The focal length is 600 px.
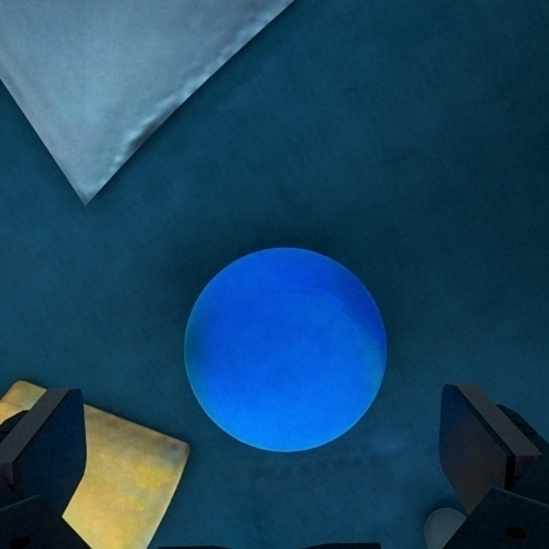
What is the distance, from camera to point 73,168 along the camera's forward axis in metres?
0.199

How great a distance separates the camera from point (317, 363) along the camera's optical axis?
6.37 inches

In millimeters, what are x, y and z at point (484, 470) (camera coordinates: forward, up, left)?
(118, -38, -41)

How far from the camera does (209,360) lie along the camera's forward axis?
0.169m

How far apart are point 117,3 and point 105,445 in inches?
5.74

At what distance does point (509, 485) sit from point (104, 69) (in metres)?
0.161

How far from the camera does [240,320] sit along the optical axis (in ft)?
0.543

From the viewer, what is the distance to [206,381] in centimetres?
17.2

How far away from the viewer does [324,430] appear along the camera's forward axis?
6.74 inches

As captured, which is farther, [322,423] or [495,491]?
[322,423]

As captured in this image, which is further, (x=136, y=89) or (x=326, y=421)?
(x=136, y=89)

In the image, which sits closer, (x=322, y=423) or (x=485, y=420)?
(x=485, y=420)

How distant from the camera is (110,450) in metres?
0.212

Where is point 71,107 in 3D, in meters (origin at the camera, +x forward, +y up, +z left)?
(0.193, 0.054, 0.065)

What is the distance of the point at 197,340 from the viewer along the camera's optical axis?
0.174 meters

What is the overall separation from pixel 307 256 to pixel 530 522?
0.112m

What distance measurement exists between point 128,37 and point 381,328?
0.118m
